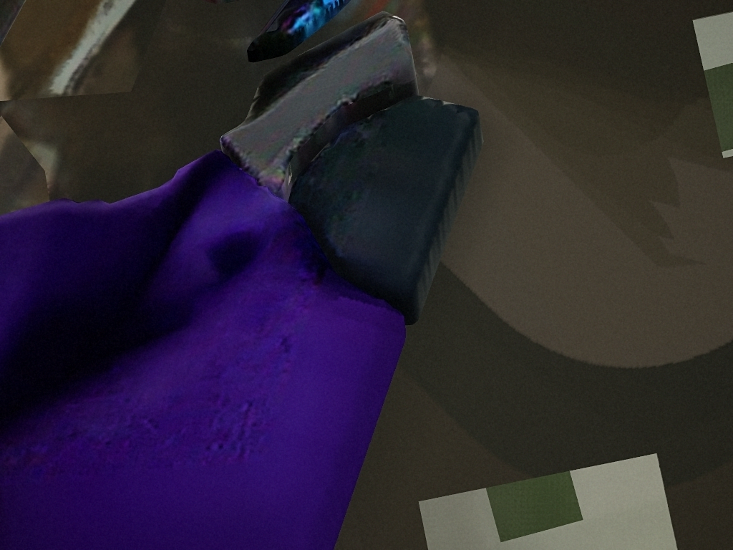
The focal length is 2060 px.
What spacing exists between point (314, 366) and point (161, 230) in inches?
2.43

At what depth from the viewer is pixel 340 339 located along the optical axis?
1.844 feet

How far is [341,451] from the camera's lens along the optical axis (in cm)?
56.6

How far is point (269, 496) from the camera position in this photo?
56.3 centimetres

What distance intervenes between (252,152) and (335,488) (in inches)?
3.76

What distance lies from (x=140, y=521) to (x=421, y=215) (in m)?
0.115

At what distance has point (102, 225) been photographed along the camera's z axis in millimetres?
582

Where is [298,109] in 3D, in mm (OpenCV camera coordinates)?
(-19, -46, 578)

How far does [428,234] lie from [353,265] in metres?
0.023

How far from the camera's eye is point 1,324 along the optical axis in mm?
570

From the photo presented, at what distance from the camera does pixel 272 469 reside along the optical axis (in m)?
0.563

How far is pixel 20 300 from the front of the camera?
57.2 centimetres

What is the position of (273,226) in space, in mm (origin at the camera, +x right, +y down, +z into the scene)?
(-25, -13, 567)

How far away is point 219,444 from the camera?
56.3cm
